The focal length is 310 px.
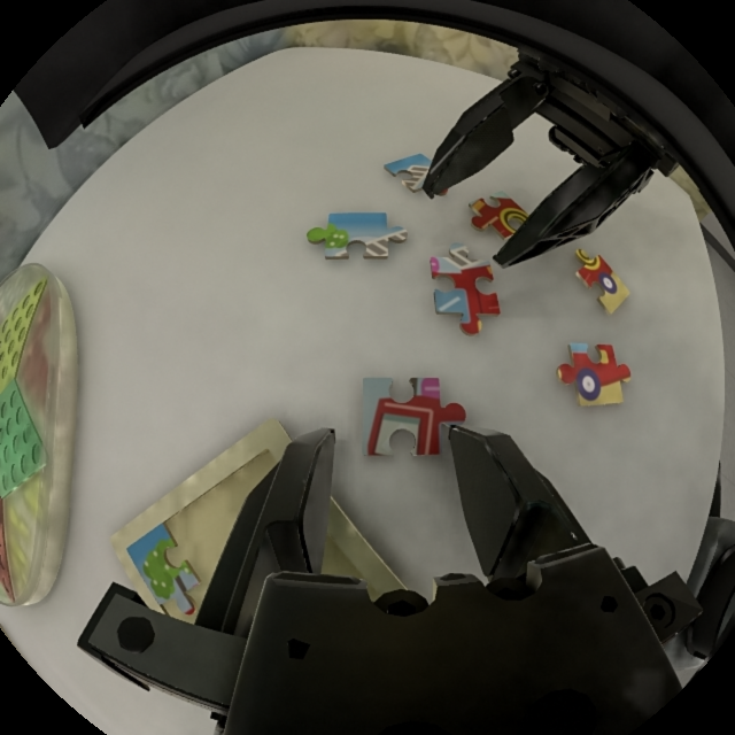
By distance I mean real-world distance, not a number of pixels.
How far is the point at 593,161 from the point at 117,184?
1.137 ft

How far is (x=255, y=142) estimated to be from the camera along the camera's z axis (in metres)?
0.179

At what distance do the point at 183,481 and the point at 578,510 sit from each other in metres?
0.170

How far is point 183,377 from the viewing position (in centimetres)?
12.4

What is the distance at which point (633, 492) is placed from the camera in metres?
0.103

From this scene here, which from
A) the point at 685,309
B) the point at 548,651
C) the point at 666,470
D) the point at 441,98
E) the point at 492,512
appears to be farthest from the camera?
the point at 441,98

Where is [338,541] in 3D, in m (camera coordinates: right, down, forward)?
(-0.010, 0.062, 0.099)

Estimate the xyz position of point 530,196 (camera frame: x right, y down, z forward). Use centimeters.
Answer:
(10.3, -10.8, 15.8)

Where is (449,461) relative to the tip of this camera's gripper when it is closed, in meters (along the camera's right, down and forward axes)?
(0.022, 0.013, 0.008)

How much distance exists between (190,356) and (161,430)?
0.119 ft

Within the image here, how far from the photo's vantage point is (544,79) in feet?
0.231

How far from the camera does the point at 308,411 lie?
119 millimetres

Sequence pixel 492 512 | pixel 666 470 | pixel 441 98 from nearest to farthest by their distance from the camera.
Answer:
pixel 492 512, pixel 666 470, pixel 441 98

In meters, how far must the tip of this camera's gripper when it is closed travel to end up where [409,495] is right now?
0.026

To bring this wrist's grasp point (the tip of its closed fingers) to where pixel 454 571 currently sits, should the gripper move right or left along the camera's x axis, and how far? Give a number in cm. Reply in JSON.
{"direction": "right", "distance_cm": 2.4}

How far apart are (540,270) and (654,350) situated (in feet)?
0.286

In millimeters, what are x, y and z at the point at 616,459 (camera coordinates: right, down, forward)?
(117, 44, 109)

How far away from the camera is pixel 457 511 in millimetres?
106

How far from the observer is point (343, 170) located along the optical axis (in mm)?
163

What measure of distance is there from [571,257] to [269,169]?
19.3 cm

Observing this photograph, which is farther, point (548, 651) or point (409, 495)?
point (409, 495)

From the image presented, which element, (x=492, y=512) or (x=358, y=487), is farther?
(x=358, y=487)

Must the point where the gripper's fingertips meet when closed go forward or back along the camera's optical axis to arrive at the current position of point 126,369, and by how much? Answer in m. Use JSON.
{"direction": "forward", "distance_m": 0.021}

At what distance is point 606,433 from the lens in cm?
11.3

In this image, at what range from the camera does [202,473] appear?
0.347 ft

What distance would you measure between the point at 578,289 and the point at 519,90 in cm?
10.5
